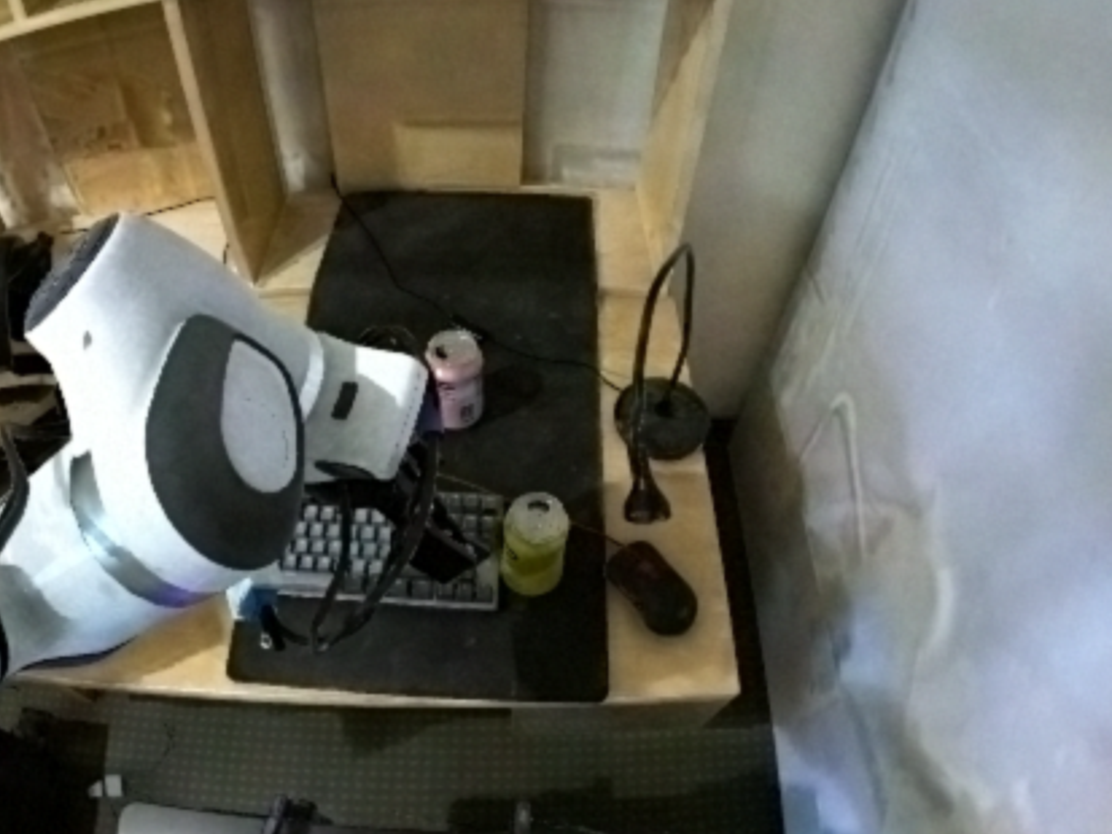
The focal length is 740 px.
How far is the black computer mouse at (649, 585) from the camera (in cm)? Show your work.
True span ≈ 11.7 cm
Edge pixels: (619, 549), (689, 632)
Span in the image = √((689 - 619)² + (632 - 549)²) = 109 px
Depth = focal length × true span / span in the image = 740 × 11.7 / 109 = 79.4 cm
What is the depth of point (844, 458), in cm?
118.4
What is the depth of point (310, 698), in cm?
71.2
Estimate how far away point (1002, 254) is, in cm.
71.9
